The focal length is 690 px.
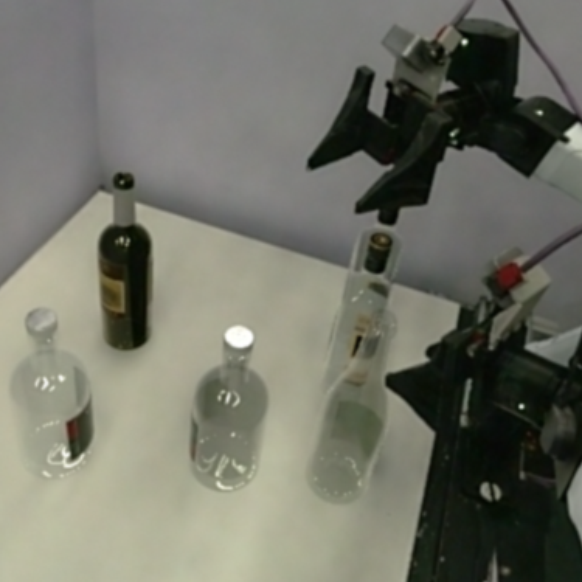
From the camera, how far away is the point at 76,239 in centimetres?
120.1

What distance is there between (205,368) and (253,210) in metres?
0.362

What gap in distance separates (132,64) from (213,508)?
0.731 m

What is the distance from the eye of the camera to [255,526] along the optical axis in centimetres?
86.8

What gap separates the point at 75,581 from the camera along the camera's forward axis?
2.598 feet

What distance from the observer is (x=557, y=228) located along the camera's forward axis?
1.111 metres

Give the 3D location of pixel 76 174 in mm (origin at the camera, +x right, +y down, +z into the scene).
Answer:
(-392, -214, 1236)

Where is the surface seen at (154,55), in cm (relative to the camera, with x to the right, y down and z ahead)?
(-23.0, -39.8, 112.4)

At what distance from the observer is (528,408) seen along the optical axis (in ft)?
1.977

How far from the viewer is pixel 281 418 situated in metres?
0.988

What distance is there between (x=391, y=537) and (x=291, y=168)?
0.611 meters

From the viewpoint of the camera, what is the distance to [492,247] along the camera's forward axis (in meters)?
1.170

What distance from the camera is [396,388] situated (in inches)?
27.45

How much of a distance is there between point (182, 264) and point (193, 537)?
487 mm
